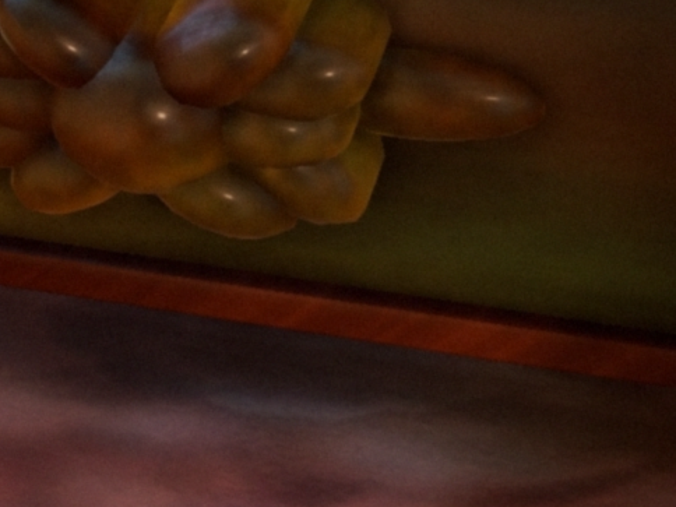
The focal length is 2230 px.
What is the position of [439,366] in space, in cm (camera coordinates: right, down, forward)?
(1.6, 1.8, 34.9)

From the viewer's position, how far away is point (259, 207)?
0.32 m

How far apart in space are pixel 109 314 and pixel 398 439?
5.4 cm

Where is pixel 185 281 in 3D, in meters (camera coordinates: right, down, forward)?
(-0.024, 0.004, 0.354)

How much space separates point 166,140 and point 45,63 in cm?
2.0

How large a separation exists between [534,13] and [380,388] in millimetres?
67

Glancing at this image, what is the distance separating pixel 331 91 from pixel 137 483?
66 millimetres

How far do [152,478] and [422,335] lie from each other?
0.05 metres

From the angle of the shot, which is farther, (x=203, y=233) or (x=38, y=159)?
(x=203, y=233)

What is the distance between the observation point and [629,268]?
0.33 metres

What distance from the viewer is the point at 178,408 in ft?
1.11

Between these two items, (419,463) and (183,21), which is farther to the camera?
(419,463)

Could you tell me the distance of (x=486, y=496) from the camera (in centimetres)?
32.5

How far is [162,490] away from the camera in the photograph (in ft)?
1.06

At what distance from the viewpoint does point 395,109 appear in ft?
1.04

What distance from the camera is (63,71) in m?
0.30

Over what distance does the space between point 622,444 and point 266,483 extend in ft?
0.18

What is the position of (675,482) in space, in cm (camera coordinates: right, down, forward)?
(4.9, 3.4, 32.8)

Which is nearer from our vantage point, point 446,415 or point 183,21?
point 183,21

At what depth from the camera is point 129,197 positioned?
34.5cm

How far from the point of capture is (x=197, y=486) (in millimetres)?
325
